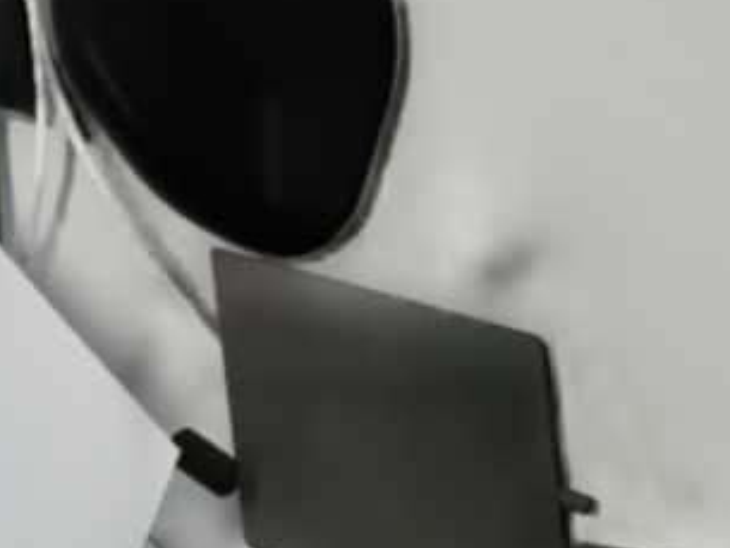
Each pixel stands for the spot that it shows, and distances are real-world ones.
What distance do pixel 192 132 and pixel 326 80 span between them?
0.047 meters

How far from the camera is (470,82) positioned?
98.1 cm

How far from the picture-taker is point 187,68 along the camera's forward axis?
989mm

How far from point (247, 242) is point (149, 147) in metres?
0.047

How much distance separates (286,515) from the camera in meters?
0.950

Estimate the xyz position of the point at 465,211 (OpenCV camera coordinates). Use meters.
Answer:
(0.032, -0.020, 0.968)

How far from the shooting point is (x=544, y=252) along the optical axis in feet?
3.129

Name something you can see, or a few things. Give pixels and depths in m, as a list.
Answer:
- portable drive [357,405]: 0.952 m
- black mouse [192,58]: 0.990 m

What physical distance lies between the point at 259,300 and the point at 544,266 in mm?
93

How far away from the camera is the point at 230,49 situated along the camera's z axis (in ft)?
3.232

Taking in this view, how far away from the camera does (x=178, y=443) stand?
38.02 inches

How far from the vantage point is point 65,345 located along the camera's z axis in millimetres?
961

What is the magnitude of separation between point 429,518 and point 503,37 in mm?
161

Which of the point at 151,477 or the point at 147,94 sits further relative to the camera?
the point at 147,94

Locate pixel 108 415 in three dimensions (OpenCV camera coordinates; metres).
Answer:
(-0.079, 0.043, 0.943)

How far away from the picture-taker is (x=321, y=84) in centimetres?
97.5
